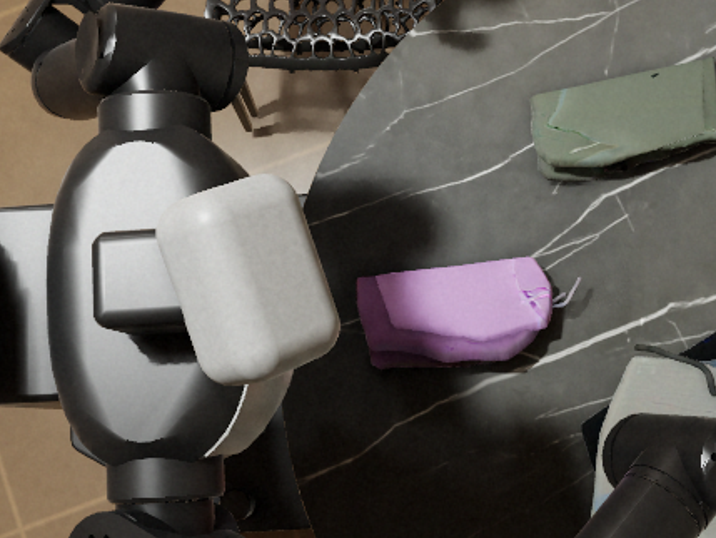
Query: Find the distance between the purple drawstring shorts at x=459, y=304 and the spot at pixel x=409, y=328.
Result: about 0.07m
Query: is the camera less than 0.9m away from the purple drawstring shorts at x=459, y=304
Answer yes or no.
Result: no
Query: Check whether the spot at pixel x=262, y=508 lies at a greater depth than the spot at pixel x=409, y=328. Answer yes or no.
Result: yes
